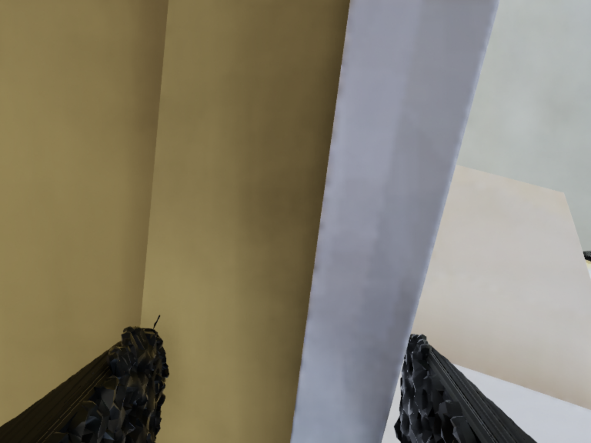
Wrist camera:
Question: What's the depth of the white board located at (x=413, y=138) in this frame, in millimetres?
Answer: 60 millimetres

Question: Which one is farther, camera-wise: the spot at (x=570, y=237) or the spot at (x=202, y=170)?
Answer: the spot at (x=570, y=237)

Question: Say whether the spot at (x=247, y=441) is located less than 80 millimetres from the camera that shot this.
Answer: no

Question: Depth reading at the spot at (x=253, y=235), in millimetres?
Answer: 116 millimetres

Question: If I'm looking through this camera, how far away is the spot at (x=141, y=277), in millimetres?
Answer: 158 millimetres

Question: distance camera the spot at (x=579, y=6)
Answer in millimetres.
Answer: 728 millimetres

Question: Find the depth of the spot at (x=281, y=366). Answer in millimetres.
Answer: 125 millimetres

